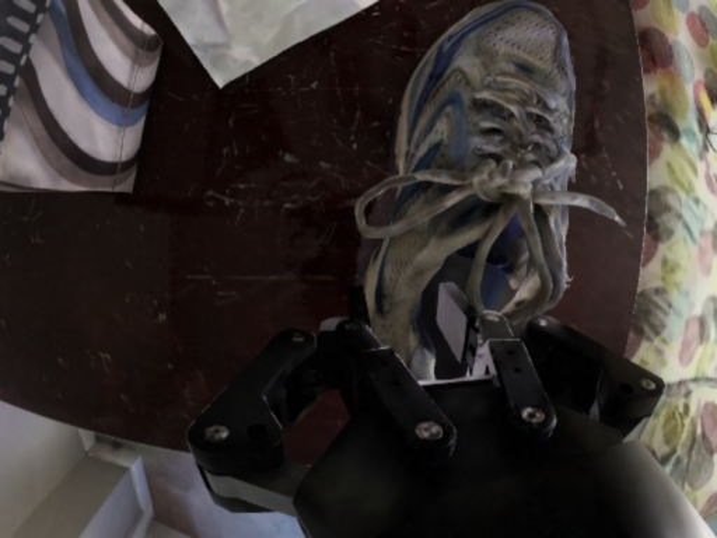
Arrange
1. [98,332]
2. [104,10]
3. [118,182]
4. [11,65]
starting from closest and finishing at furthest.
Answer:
[11,65]
[104,10]
[118,182]
[98,332]

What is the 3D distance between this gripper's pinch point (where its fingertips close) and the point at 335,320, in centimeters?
4.4

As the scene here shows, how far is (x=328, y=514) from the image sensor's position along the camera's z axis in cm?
5.8

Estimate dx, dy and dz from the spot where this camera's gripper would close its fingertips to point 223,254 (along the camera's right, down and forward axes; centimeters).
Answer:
(-11.0, -2.6, 5.8)

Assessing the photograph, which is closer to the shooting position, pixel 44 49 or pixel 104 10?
pixel 44 49

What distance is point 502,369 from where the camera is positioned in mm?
92

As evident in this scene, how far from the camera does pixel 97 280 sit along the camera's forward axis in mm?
227

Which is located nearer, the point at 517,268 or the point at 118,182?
the point at 517,268

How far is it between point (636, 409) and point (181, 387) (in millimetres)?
273

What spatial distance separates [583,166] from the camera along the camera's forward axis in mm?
240

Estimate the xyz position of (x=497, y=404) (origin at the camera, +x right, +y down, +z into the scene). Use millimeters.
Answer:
(36, 35, 86)

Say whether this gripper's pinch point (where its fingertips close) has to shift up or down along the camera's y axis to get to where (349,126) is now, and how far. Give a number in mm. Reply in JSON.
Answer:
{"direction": "up", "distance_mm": 108}

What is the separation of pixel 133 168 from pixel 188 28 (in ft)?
0.349

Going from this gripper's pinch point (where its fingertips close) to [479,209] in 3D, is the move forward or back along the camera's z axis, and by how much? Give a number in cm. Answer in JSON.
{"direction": "back", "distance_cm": 3.1}

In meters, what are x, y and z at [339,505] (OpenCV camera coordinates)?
(-0.004, 0.045, 0.060)

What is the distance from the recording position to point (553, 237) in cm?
13.7

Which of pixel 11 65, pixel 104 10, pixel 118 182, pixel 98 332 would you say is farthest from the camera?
pixel 98 332

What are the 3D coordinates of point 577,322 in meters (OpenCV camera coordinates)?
(0.178, 0.044, 0.258)

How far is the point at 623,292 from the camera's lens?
0.848 feet

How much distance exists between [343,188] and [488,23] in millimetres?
139

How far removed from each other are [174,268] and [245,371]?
165mm

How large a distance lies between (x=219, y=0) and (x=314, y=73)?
0.097 m

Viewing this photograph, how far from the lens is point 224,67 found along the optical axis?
0.209 m

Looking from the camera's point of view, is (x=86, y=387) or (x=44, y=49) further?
(x=86, y=387)

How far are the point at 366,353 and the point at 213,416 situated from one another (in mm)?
45

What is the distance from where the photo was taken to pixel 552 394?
11.7 centimetres

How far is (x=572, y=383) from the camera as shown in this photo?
0.107 metres
